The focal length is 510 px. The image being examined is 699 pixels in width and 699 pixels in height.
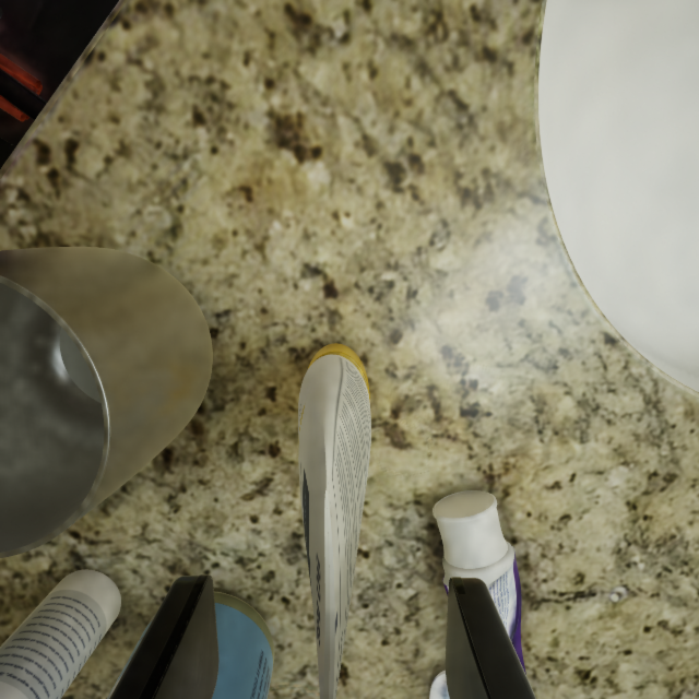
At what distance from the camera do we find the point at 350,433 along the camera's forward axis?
0.130 metres

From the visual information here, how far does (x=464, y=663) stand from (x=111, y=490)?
0.110 m

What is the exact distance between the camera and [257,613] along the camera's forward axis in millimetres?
255

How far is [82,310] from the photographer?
0.430 feet

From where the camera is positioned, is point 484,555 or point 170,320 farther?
point 484,555

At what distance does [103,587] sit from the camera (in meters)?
0.248

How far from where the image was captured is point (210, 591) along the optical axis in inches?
3.64

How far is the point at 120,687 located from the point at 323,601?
3.2 cm

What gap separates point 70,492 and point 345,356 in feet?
0.367

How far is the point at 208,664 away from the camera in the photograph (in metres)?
0.090

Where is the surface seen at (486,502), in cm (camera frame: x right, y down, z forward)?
(6.2, 6.9, 22.9)

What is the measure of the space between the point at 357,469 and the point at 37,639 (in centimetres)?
17.7

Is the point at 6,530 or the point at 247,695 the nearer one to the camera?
the point at 6,530

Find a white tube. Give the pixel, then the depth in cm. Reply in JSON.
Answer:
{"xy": [327, 416], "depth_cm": 11.2}

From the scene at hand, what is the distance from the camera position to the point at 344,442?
118 mm

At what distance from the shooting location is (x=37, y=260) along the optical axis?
14.0cm

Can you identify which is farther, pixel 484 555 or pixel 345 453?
pixel 484 555

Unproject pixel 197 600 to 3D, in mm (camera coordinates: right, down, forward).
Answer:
(-25, 42, 85)
